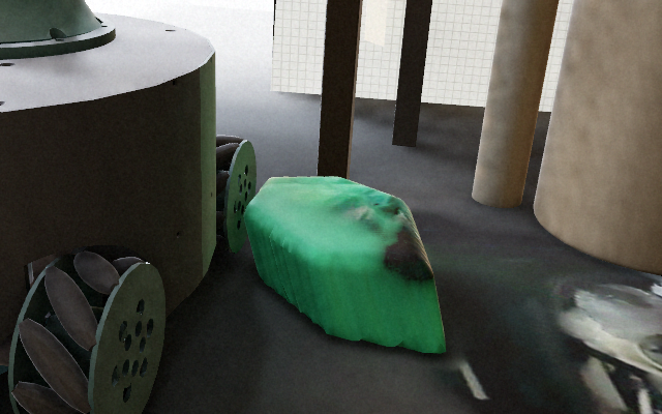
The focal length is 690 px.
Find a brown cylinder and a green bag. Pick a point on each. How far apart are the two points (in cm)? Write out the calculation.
Brown cylinder: pixel (517, 99), depth ≈ 96.6 cm
Green bag: pixel (322, 228), depth ≈ 72.0 cm
Gap across the image ≈ 32.2 cm
Depth gap = 96.6 − 72.0 = 24.6 cm
Distance = √(gap across the image² + depth gap²) = √(32.2² + 24.6²) = 40.5 cm
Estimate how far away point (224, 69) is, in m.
1.784
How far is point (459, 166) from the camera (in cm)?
119.9
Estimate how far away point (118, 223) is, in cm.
52.8
